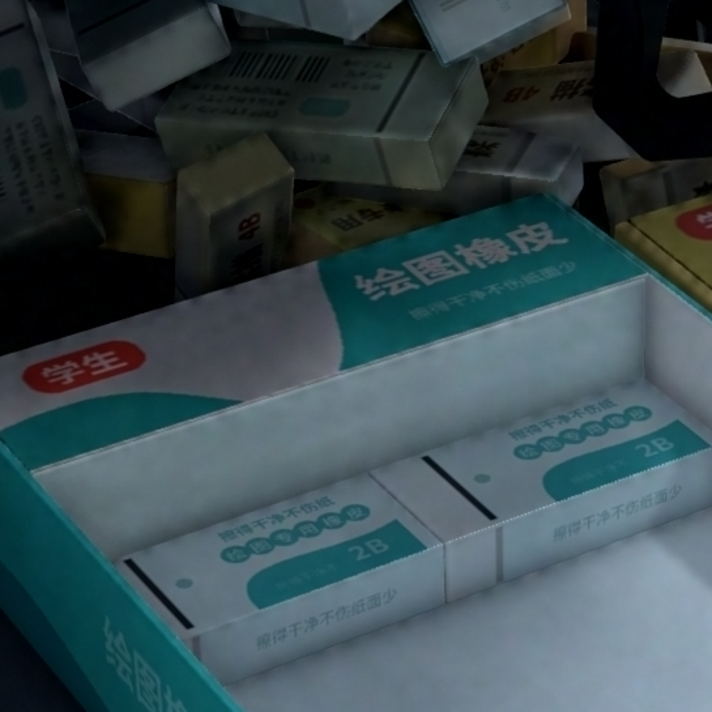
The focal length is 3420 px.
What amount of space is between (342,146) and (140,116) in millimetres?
72

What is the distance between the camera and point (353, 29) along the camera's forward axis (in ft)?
1.897

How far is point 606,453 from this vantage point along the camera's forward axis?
1.825ft

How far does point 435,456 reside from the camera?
1.829ft

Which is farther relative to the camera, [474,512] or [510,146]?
[510,146]

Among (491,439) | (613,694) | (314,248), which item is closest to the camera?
(613,694)

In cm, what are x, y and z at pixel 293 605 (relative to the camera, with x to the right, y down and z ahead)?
(-1.0, 3.8, 52.6)

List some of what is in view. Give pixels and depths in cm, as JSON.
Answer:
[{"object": "boxed eraser", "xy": [303, 571], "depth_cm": 53.1}]

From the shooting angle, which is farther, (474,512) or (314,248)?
(314,248)

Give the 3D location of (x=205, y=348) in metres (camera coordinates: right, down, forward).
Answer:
(-0.024, -0.001, 0.551)

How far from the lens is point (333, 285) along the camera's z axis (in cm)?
56.7

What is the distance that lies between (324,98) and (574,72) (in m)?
0.048

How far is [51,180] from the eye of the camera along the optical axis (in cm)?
60.4

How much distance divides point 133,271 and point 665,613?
6.24 inches

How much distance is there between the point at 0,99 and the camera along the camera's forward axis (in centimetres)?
61.5

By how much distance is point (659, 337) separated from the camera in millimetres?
570

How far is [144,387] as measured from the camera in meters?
0.542

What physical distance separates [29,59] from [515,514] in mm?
138
